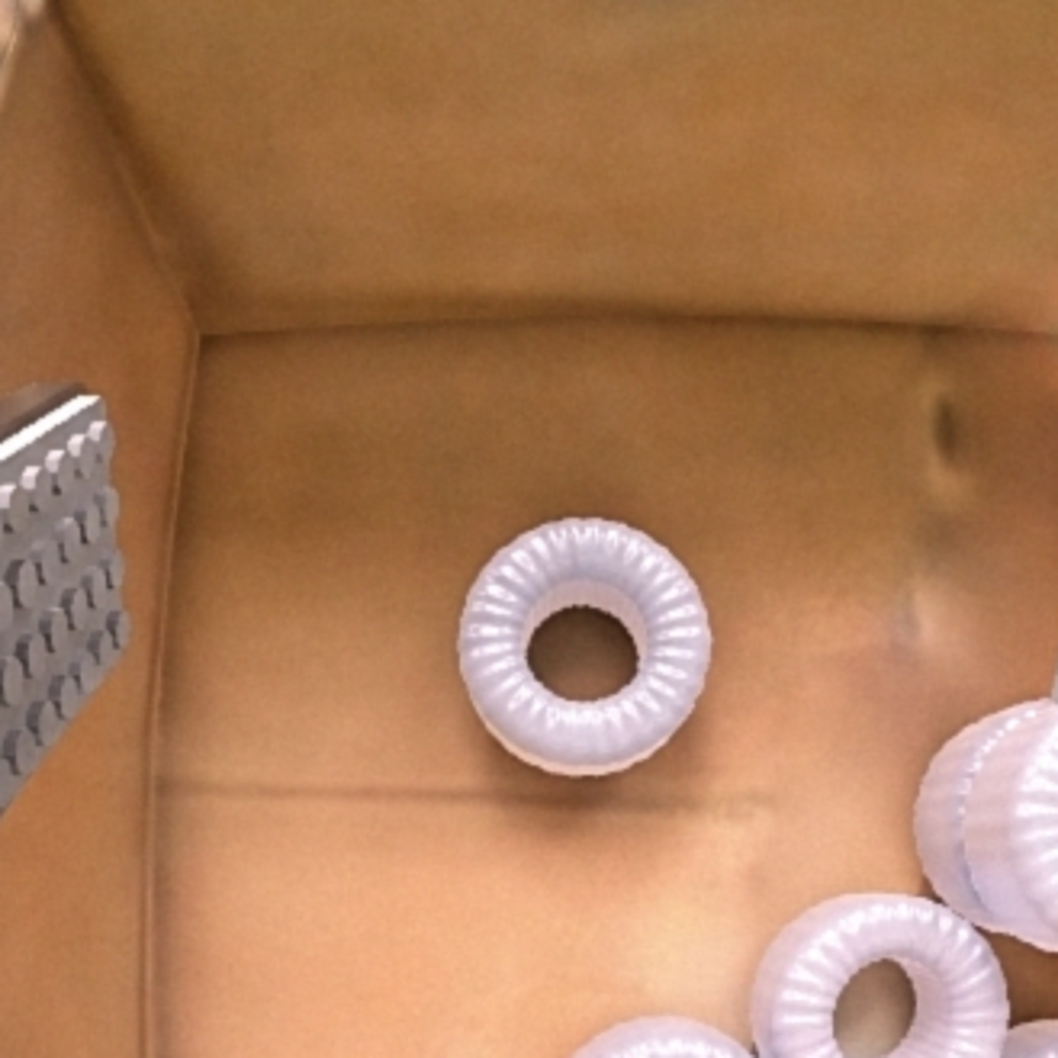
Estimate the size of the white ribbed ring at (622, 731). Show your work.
Real size ≈ 6.5 cm
Opposite edges: (492, 735), (671, 556)
Size in pixels = √((671 - 492)² + (735 - 556)²) = 253 px
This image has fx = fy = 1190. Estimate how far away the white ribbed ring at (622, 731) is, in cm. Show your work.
Distance from the camera = focal length · real size / size in pixels = 1190 · 6.5 / 253 = 30.6 cm
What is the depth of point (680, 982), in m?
0.33
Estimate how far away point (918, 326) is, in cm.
36.5
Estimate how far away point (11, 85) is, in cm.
18.3
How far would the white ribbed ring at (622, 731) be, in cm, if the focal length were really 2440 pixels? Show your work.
Distance from the camera = focal length · real size / size in pixels = 2440 · 6.5 / 253 = 62.7 cm
